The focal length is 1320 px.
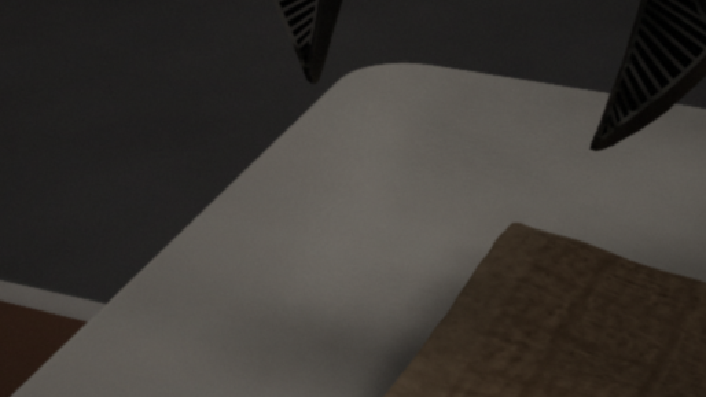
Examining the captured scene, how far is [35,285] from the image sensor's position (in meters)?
1.951

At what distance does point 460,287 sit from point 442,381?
83mm

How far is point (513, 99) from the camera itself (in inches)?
25.91

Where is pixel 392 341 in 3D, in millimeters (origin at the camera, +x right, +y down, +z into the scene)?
(14, 51, 469)

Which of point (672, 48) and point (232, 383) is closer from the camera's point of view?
point (672, 48)

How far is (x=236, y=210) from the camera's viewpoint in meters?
0.552

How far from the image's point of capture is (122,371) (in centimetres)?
45.0

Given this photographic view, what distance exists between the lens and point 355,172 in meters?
0.585

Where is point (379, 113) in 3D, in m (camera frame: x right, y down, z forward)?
(0.013, -0.041, 0.641)

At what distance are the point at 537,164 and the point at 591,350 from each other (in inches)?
6.71

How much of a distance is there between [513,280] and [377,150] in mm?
162

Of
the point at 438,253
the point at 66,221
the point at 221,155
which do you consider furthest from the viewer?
the point at 221,155

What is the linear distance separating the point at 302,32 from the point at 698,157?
0.241 meters

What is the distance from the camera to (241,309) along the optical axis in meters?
0.485

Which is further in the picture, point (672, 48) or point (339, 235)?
point (339, 235)

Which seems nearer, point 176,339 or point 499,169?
point 176,339

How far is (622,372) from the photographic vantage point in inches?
16.86

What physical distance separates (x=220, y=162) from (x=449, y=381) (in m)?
1.906

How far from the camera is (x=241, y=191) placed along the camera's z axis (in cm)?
56.7

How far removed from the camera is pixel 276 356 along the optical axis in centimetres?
45.9

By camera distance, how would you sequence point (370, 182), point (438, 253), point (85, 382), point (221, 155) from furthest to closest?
point (221, 155) → point (370, 182) → point (438, 253) → point (85, 382)

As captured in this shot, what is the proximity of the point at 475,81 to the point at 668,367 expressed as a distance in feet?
0.891

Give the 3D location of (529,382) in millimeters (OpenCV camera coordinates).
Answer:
(56, 59, 422)
